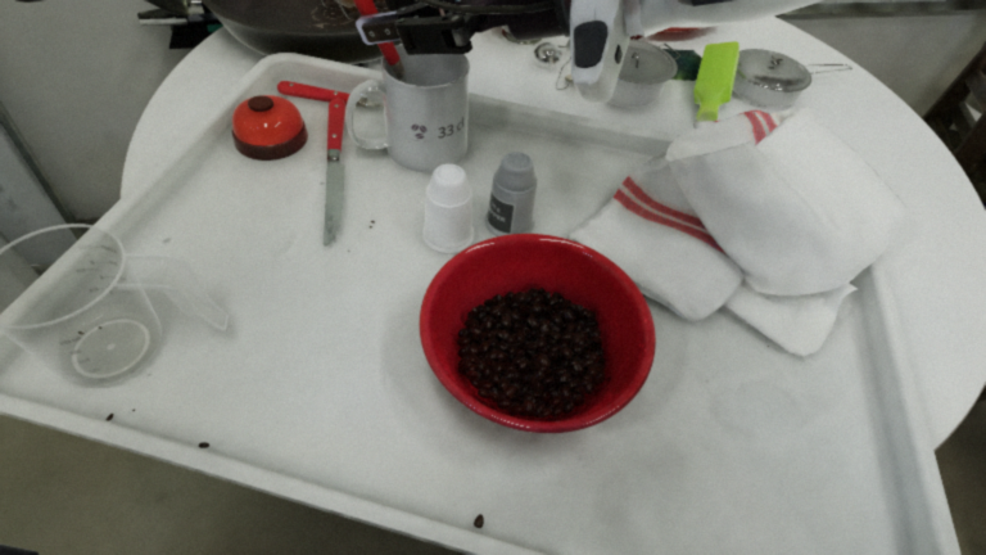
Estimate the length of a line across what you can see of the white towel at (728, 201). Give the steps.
Actual size ~ 20.7 cm
Edge pixels: (658, 152), (854, 290)
Size in the image = sqrt((854 - 658)**2 + (290 - 152)**2) = 240 px
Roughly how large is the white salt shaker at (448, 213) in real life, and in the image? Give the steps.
Actual size ~ 7.9 cm
Edge pixels: (448, 164), (448, 254)
Size in the image = 254 - 164 = 90 px
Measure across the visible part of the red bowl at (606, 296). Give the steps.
Actual size ~ 16.1 cm
Edge pixels: (424, 295), (650, 371)
Size in the image = sqrt((650 - 424)**2 + (371 - 295)**2) = 238 px
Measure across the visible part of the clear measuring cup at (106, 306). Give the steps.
Actual size ~ 10.6 cm
Edge pixels: (67, 225), (137, 370)
Size in the image = sqrt((137 - 67)**2 + (370 - 225)**2) = 161 px
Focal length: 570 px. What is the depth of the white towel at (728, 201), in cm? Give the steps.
Depth = focal length * actual size / size in the image = 570 * 20.7 / 240 = 49.2 cm
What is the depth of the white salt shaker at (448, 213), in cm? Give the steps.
Depth = focal length * actual size / size in the image = 570 * 7.9 / 90 = 50.0 cm
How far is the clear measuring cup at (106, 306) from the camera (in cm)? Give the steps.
Depth = focal length * actual size / size in the image = 570 * 10.6 / 161 = 37.5 cm
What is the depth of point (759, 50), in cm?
72.4
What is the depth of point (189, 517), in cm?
102.1
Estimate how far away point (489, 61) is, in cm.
71.3
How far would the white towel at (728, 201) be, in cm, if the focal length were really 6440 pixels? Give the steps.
Depth = focal length * actual size / size in the image = 6440 * 20.7 / 240 = 555.5 cm
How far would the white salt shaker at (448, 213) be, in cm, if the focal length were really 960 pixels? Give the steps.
Depth = focal length * actual size / size in the image = 960 * 7.9 / 90 = 84.3 cm
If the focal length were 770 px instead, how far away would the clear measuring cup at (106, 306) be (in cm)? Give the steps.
Depth = focal length * actual size / size in the image = 770 * 10.6 / 161 = 50.7 cm
